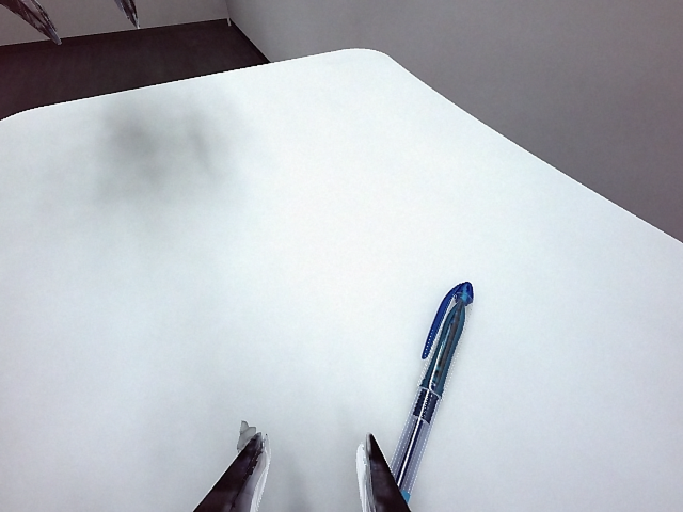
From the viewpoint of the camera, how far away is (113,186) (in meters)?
0.222

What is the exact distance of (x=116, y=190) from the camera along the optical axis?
21.9 centimetres

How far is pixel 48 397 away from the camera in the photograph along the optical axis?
0.129 m

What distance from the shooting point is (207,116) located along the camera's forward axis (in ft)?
0.951

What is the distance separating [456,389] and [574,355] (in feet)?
0.215

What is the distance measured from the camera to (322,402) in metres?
0.128

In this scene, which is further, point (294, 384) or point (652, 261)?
point (652, 261)

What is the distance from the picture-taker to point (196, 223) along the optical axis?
0.646ft

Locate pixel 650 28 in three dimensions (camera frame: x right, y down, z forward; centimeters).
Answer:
(42.0, -31.0, 38.0)

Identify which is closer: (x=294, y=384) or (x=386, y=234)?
(x=294, y=384)

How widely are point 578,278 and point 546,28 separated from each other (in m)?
0.556

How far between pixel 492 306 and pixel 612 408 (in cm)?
6.3

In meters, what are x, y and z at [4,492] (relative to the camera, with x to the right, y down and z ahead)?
(-0.131, 0.092, 0.109)

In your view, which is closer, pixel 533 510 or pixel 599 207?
pixel 533 510

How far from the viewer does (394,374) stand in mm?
135

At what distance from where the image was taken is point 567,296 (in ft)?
0.530

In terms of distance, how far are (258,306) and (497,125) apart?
2.273 ft
